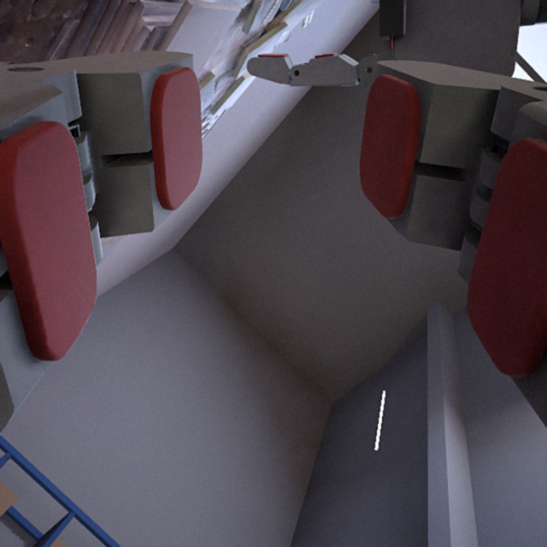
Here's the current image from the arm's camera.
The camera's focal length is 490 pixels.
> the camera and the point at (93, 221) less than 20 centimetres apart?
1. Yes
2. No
1
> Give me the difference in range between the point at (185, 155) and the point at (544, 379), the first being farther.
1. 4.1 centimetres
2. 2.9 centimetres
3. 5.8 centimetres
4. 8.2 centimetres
3
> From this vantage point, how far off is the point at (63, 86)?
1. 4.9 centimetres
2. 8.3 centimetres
2
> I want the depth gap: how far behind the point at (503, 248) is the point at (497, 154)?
2.3 centimetres.
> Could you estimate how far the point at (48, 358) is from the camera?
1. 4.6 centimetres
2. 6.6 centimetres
2
